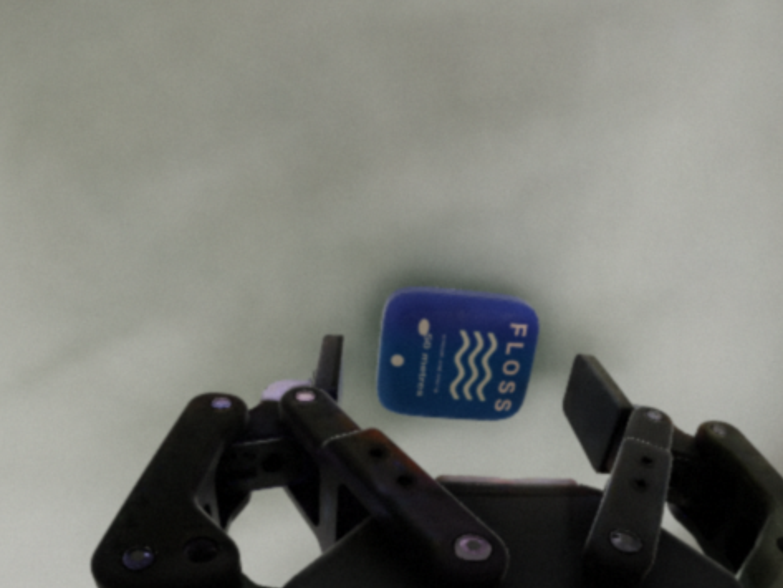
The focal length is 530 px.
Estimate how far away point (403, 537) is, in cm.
7.9
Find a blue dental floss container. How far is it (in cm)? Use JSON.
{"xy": [459, 355], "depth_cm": 16.8}
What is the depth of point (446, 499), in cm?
8.4
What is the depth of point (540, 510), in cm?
9.0
